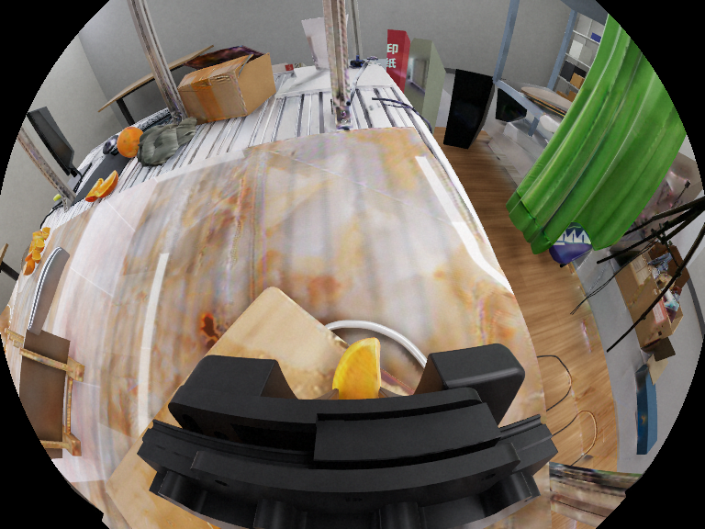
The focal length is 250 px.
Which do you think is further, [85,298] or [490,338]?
[85,298]

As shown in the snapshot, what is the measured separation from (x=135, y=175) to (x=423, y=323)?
0.59 meters

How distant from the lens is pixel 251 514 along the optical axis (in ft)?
0.08

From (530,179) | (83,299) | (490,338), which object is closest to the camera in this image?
(490,338)

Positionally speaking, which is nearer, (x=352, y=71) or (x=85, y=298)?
(x=85, y=298)

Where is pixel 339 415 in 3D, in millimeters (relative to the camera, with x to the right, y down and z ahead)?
(-2, 24, 34)

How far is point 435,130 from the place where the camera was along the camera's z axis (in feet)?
5.42

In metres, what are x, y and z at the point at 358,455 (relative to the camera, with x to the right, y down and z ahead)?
(0.001, 0.027, 0.028)

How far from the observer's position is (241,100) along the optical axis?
1.241ft

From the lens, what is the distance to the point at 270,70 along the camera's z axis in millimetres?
411

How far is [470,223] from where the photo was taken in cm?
25.4

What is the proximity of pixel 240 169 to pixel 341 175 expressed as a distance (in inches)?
6.09

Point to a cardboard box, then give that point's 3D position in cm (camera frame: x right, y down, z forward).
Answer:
[246, 84], at (-20.8, -35.2, 36.5)

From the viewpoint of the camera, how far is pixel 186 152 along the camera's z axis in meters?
0.36

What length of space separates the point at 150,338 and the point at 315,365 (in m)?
0.19

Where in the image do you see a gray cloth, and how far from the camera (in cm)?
[148,153], 34.4 cm

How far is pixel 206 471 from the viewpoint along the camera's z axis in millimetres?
22

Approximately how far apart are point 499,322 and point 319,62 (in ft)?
2.30

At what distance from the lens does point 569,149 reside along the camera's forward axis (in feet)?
1.82
